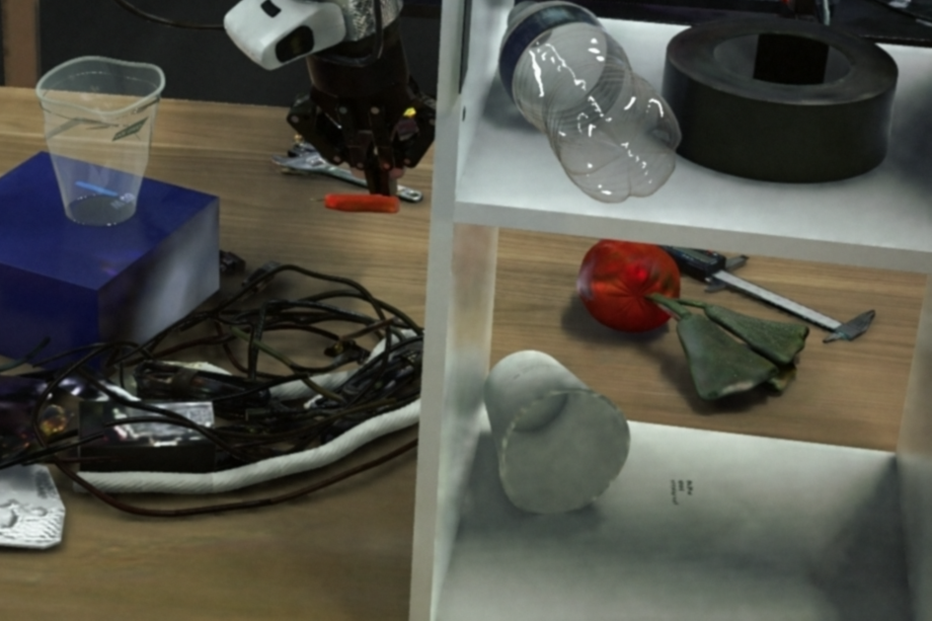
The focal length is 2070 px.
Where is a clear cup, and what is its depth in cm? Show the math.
Location: (93, 176)
Endpoints: (79, 223), (104, 57)
Apparent size = sqrt((104 - 79)^2 + (223 - 57)^2) = 168 px
Physical size ≈ 13.0 cm
Distance from the camera = focal length * physical size / apparent size = 2070 * 13.0 / 168 = 160.2 cm
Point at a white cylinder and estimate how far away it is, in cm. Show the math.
Location: (547, 442)
Endpoints: (494, 443), (624, 415)
Apparent size = sqrt((624 - 494)^2 + (443 - 415)^2) = 133 px
Physical size ≈ 8.7 cm
Distance from the camera = focal length * physical size / apparent size = 2070 * 8.7 / 133 = 135.4 cm
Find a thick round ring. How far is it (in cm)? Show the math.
Location: (843, 80)
Endpoints: (661, 84), (892, 115)
Apparent size = sqrt((892 - 661)^2 + (115 - 84)^2) = 233 px
Physical size ≈ 12.6 cm
Distance from the camera = focal length * physical size / apparent size = 2070 * 12.6 / 233 = 111.9 cm
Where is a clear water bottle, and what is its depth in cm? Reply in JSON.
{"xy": [607, 135], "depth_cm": 106.9}
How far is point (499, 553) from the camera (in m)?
1.32
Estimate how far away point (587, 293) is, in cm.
160.0
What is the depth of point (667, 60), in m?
1.16
